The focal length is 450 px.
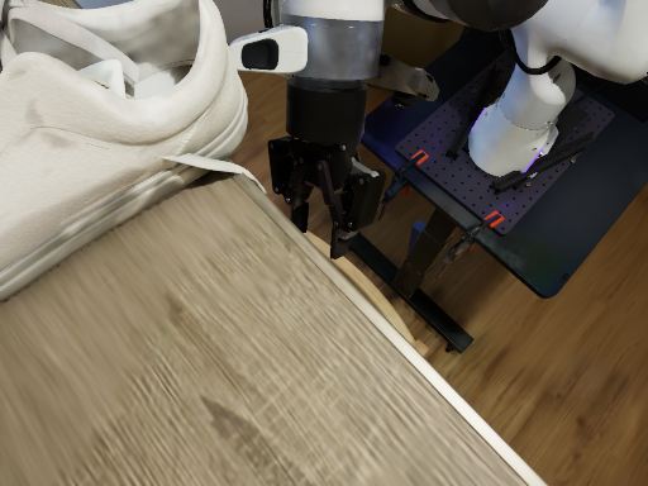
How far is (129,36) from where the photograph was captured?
0.27 metres

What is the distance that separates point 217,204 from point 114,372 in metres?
0.12

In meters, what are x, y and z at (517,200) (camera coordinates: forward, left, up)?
(0.969, -0.413, 0.091)

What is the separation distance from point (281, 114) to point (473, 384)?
1.38 metres

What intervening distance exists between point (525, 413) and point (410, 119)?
112.8cm

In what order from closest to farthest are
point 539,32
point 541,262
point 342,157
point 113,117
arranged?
point 113,117 → point 342,157 → point 539,32 → point 541,262

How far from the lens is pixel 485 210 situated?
3.136 ft

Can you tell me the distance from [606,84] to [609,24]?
51.3cm

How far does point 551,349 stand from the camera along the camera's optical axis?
1661mm

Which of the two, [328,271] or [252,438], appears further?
[328,271]

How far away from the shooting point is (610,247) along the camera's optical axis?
6.037ft

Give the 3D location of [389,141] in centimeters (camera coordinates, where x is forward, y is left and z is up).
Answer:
(103.6, -14.9, 23.3)

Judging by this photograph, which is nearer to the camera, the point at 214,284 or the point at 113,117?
the point at 113,117

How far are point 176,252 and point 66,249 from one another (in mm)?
65

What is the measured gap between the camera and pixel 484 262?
1.79 m

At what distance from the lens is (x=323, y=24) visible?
13.74 inches

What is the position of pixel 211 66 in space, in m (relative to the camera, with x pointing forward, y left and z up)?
(0.248, 0.061, 0.097)

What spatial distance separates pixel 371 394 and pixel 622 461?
171.2 centimetres

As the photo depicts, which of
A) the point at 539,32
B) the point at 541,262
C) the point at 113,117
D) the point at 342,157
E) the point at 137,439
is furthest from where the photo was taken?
the point at 541,262

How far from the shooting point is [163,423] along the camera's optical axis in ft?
0.83

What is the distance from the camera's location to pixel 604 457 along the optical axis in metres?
1.52

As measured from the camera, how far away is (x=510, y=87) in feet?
2.75

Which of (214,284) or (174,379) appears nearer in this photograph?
(174,379)
